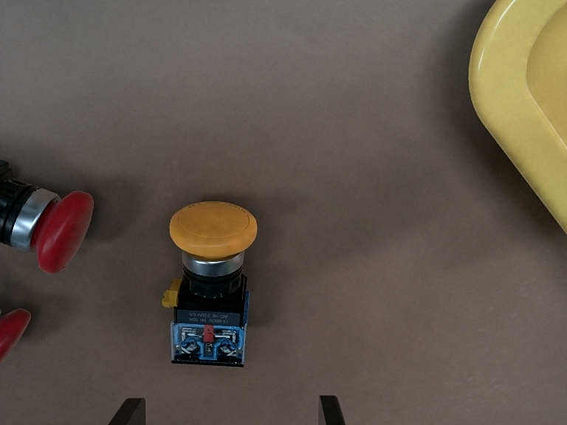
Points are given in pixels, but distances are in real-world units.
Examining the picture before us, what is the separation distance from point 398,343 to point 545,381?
0.326 ft

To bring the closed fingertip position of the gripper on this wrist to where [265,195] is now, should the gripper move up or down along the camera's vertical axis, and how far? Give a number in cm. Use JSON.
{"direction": "up", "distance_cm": 8.1}

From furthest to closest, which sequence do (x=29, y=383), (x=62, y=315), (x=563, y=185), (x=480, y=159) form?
(x=29, y=383)
(x=62, y=315)
(x=480, y=159)
(x=563, y=185)

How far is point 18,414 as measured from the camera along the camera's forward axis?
0.899 ft

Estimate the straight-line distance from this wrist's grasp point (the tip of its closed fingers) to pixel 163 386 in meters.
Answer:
0.13

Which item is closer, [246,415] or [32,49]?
[32,49]

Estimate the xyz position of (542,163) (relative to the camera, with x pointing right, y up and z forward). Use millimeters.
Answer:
(103, 20, 177)

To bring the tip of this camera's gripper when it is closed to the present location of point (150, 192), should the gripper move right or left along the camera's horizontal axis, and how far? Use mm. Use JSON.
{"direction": "left", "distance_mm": 46}

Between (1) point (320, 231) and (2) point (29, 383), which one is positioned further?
(2) point (29, 383)

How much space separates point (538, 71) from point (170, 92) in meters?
0.16

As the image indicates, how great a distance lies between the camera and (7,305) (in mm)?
240

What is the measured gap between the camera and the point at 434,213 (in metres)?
0.22

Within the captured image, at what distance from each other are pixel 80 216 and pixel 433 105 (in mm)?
163

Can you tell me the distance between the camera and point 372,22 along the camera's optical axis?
0.18 m

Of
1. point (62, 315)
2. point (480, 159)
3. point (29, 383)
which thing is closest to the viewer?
point (480, 159)

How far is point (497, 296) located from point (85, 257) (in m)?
0.22

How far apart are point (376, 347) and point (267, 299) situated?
0.237ft

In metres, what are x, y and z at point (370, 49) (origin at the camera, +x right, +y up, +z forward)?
(0.037, 0.069, 0.188)

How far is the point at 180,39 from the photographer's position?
0.607ft

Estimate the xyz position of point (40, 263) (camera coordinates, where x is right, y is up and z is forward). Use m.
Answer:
(-0.101, -0.021, 0.185)

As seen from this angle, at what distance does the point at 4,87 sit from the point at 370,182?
169mm

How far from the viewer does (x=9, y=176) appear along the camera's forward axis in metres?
0.20

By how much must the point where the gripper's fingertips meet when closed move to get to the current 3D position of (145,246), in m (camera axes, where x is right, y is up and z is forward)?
(-0.053, 0.055, 0.070)

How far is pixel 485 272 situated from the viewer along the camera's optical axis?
0.24 meters

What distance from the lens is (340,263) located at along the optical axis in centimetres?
23.3

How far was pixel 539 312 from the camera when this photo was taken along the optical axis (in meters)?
0.25

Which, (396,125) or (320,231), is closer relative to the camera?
(396,125)
